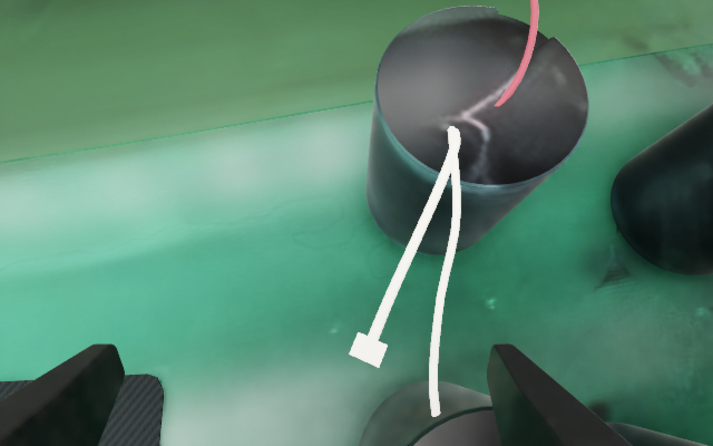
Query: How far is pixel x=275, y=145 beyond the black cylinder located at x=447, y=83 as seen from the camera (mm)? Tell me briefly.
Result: Close to 104 mm.
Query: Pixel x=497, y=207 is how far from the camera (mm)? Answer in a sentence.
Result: I'd estimate 152 mm.
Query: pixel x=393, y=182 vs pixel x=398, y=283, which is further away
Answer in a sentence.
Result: Pixel x=393, y=182 is further away.
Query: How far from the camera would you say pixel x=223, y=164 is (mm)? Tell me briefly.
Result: Roughly 242 mm from the viewpoint.
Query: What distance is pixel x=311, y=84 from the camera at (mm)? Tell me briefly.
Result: Estimated at 283 mm.
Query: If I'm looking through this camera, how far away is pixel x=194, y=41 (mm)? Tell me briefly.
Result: Somewhere near 294 mm.
